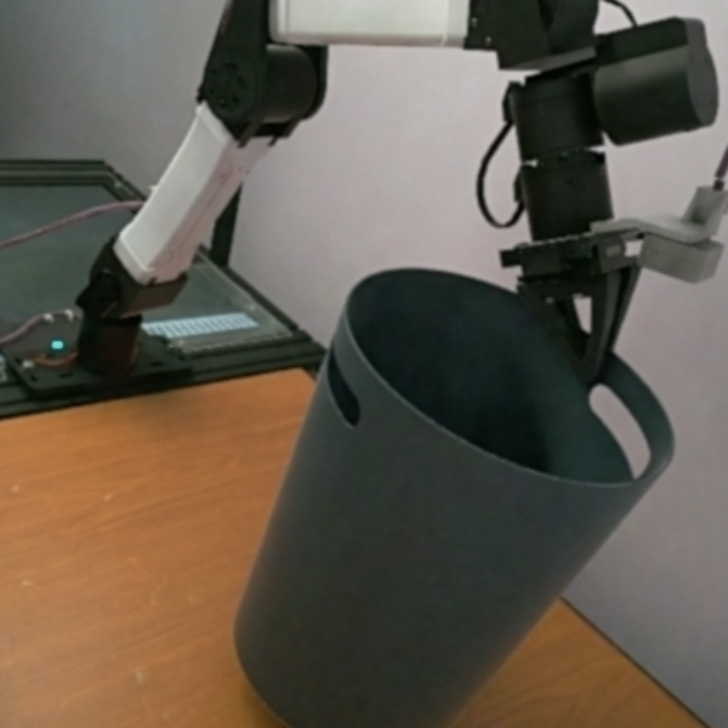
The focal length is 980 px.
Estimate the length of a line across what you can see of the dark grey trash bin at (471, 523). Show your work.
Real span: about 19.7 cm
Opposite edges: (304, 418), (544, 616)
Apparent span = sqrt((544 - 304)^2 + (616 - 418)^2) = 311 px
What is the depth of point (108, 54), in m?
1.543
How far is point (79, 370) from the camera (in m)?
1.033
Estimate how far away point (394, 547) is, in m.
0.584
